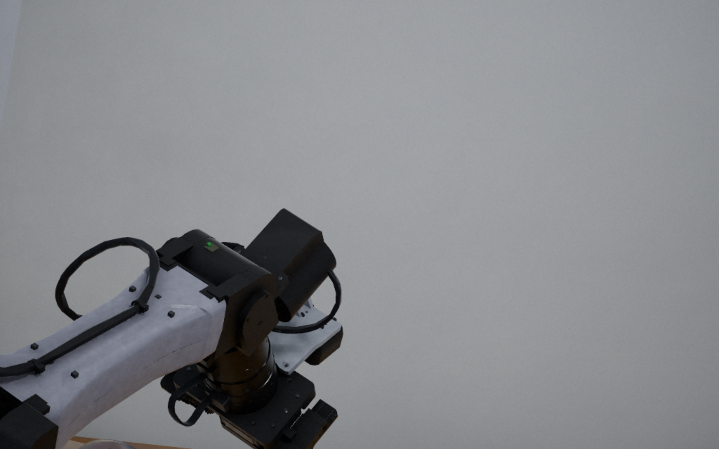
The real-world distance between the spot at pixel [78, 329] and the spot at pixel [291, 424] is approximately 28.8 cm.
The real-world distance between the spot at pixel [171, 400] and the spot at pixel [250, 250] is approximately 12.6 cm.
The real-world distance between the spot at pixel [263, 324] and the spot at pixel [228, 325] is approximately 4.2 cm.
Comparing the spot at pixel [228, 325] with the spot at pixel [97, 447], the nearer to the camera is the spot at pixel [228, 325].
The depth of the spot at pixel [171, 400] is 106.8 cm.
The offset in depth of the spot at pixel [250, 250] relative to the spot at pixel [78, 329] is 16.7 cm.
The image puts the spot at pixel [263, 324] at a depth of 102.8 cm.
The distance from the camera to the spot at pixel [291, 424] is 115.1 cm.
